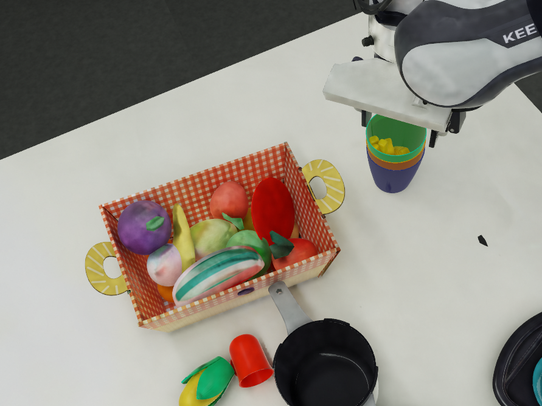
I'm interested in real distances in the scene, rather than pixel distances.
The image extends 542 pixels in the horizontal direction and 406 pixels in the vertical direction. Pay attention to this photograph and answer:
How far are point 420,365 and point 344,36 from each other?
1.877ft

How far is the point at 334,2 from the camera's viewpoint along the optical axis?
2.236 m

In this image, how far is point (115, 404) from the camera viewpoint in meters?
0.788

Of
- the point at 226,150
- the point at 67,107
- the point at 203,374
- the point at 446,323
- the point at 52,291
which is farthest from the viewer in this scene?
the point at 67,107

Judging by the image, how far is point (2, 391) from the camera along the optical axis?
81.1 cm

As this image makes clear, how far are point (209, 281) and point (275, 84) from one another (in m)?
0.418

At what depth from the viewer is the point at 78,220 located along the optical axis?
36.90 inches

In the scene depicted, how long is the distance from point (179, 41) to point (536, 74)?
3.900ft

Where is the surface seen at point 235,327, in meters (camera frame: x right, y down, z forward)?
(-0.047, 0.165, 0.825)

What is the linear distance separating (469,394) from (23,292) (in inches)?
24.07

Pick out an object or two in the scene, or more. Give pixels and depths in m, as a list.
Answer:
- round purple toy (139, 233): 0.782 m
- toy watermelon slice (204, 275): 0.745 m
- toy banana (179, 222): 0.821 m
- pinkish-red toy fruit (235, 201): 0.826 m
- black pot (326, 353): 0.788 m
- small red cup (254, 369): 0.749 m

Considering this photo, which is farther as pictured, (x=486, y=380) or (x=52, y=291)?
(x=52, y=291)

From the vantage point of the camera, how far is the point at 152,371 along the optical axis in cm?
80.5

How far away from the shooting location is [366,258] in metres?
0.857

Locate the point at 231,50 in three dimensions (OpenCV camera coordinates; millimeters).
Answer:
(-137, -526, 2165)

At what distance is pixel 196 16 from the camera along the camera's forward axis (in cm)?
227.2

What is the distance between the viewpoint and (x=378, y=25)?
2.110ft

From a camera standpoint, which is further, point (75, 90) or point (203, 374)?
point (75, 90)
